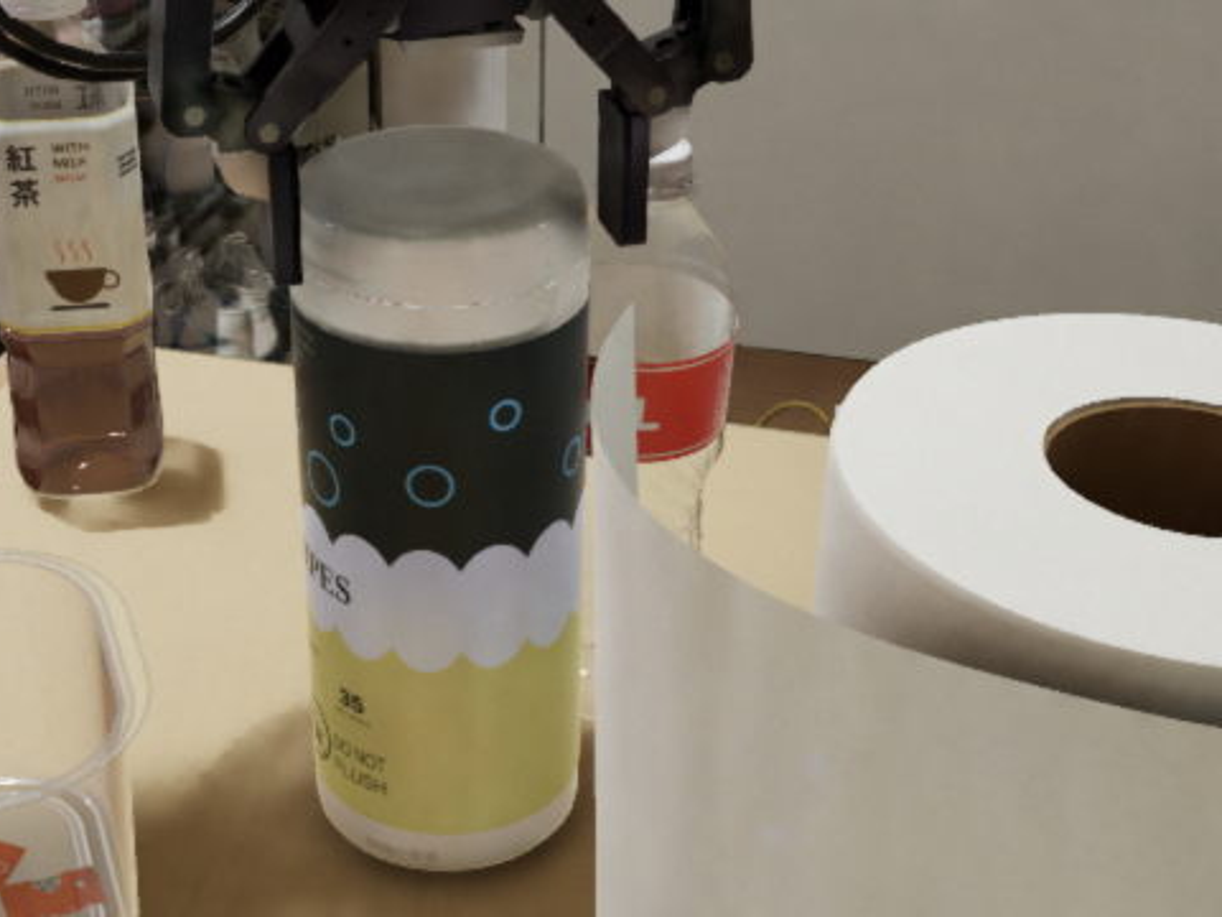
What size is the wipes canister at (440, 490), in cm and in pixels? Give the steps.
Actual size ≈ 22.6 cm
Edge pixels: (440, 125), (440, 870)
Size in the image = 870 - 125 = 745 px
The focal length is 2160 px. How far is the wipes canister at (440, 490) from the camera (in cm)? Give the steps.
Depth = focal length * actual size / size in the image = 2160 * 22.6 / 745 = 65.5 cm
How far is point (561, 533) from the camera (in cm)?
62.3
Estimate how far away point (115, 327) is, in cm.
82.0
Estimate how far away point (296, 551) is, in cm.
82.9
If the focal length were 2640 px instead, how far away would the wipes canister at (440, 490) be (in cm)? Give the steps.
Depth = focal length * actual size / size in the image = 2640 * 22.6 / 745 = 80.1 cm
